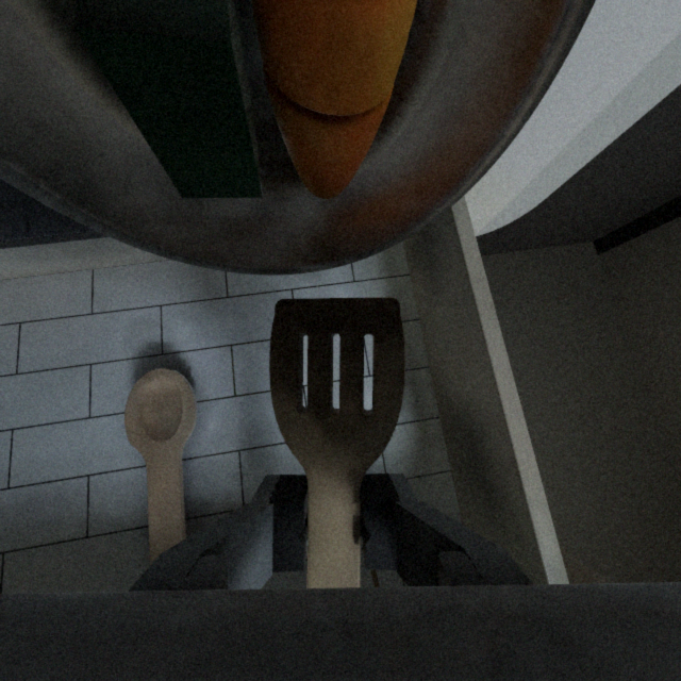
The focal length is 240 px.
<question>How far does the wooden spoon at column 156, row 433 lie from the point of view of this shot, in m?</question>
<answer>Looks like 0.14 metres.</answer>
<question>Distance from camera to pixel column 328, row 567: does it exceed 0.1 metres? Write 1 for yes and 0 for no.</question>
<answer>0</answer>
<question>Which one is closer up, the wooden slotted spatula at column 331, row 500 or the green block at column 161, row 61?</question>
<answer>The green block is the nearer one.</answer>
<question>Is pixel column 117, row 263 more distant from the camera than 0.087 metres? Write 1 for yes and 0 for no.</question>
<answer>1</answer>
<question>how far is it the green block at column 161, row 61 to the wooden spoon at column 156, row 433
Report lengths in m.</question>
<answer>I get 0.16 metres.</answer>
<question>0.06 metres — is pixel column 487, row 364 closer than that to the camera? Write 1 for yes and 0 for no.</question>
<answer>0</answer>
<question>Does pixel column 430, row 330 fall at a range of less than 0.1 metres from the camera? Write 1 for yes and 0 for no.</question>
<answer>0</answer>
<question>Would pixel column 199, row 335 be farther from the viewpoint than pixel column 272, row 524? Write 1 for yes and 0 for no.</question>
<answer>1</answer>
